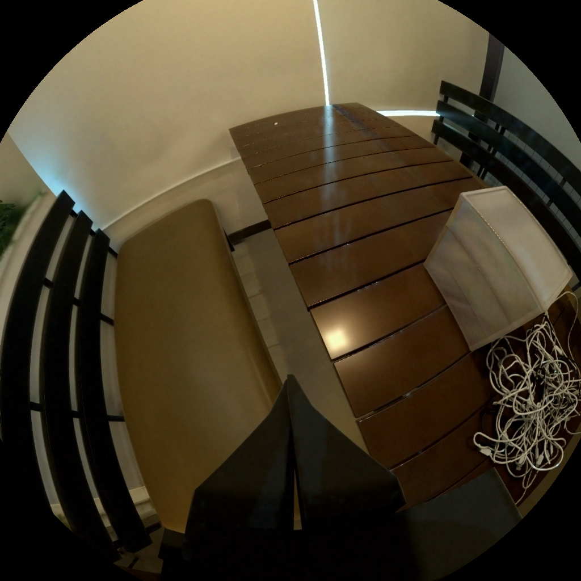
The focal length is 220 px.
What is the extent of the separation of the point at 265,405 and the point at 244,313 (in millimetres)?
300

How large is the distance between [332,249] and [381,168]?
28.9cm

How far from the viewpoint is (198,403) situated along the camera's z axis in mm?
582

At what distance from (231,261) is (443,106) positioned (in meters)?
1.559

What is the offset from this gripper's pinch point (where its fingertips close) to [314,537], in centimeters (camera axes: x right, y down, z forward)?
(0.4, -0.3, -8.2)

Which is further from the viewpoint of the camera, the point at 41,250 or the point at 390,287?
the point at 41,250

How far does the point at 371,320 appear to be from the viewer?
30.1 centimetres

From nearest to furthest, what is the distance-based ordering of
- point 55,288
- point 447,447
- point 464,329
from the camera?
point 447,447 < point 464,329 < point 55,288

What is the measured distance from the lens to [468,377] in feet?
0.773

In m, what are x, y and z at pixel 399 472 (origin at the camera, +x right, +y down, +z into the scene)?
(0.139, 0.233, 0.197)

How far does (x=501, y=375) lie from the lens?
0.220 m

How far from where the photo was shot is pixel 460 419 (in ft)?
0.691

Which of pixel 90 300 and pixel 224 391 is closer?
pixel 224 391

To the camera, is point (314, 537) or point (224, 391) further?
point (224, 391)

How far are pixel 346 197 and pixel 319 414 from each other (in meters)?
0.441

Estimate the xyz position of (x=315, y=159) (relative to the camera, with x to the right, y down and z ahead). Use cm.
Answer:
(6.3, -33.6, 50.8)

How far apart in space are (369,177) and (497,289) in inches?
14.87

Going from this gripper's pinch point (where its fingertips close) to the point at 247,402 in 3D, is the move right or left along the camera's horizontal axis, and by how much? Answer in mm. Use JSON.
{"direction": "left", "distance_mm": 122}

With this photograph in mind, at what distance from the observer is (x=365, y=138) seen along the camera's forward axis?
54.9cm

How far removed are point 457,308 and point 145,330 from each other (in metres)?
0.928

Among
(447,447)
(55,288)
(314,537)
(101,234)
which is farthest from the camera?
(101,234)

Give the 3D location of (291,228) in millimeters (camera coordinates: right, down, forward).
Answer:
(3, -114, 401)

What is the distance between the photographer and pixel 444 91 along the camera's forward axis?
0.734 m

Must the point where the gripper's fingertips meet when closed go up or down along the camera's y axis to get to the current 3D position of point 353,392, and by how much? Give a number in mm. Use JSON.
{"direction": "down", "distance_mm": 83}

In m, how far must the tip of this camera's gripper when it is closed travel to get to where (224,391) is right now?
0.581

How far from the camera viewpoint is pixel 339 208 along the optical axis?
41.5 centimetres

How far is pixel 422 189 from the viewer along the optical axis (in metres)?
0.415
